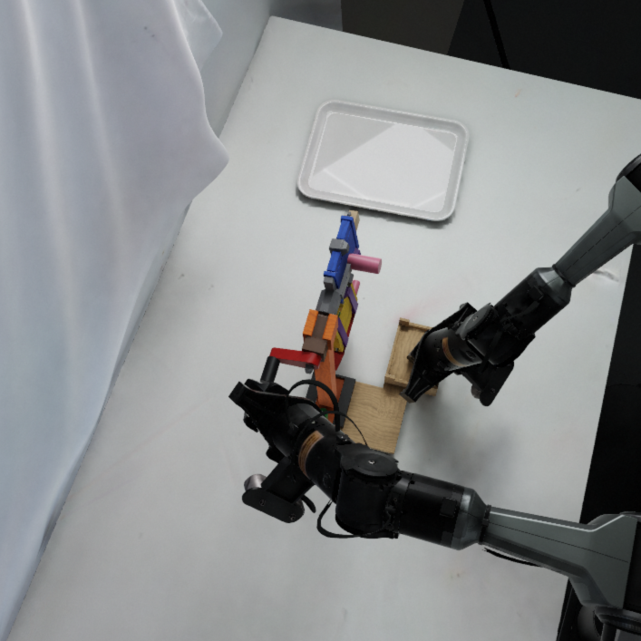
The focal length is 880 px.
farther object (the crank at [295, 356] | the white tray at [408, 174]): The white tray.
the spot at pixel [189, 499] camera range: 125 centimetres.
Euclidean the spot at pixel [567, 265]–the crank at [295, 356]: 33 centimetres.
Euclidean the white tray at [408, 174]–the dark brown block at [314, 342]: 52 centimetres.
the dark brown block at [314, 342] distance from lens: 101 centimetres.
